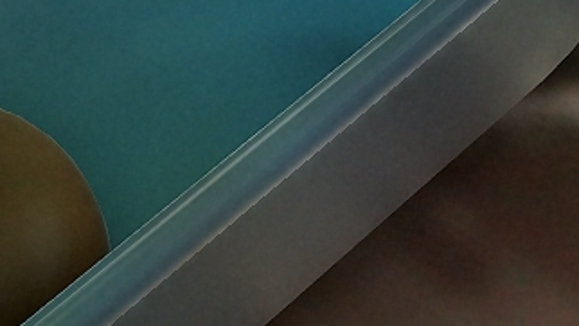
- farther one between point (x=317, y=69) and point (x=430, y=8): point (x=317, y=69)
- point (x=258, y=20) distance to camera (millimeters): 202
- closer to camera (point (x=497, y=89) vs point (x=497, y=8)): point (x=497, y=8)
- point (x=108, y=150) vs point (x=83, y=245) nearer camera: point (x=83, y=245)
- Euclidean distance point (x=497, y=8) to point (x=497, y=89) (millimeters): 29
